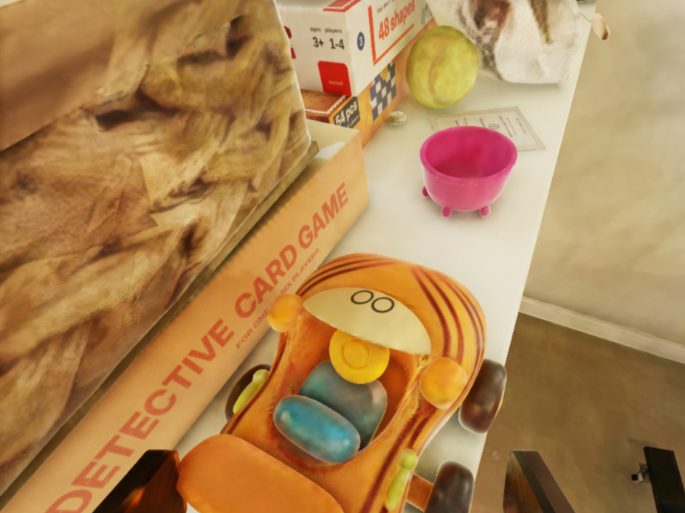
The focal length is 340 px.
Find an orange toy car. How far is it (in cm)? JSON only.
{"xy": [311, 469], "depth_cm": 9.6}
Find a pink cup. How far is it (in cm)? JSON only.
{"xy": [477, 158], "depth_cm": 23.6}
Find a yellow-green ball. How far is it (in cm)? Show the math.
Position in the image: (455, 75)
Edges: (415, 42), (467, 94)
Size in the image = √((467 − 415)² + (94 − 42)²) = 74 px
Actual size ≈ 5.9 cm
Distance from the camera = focal length × actual size / size in the image = 340 × 5.9 / 74 = 27.1 cm
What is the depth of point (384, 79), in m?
0.28
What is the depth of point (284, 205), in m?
0.16
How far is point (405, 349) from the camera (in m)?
0.10
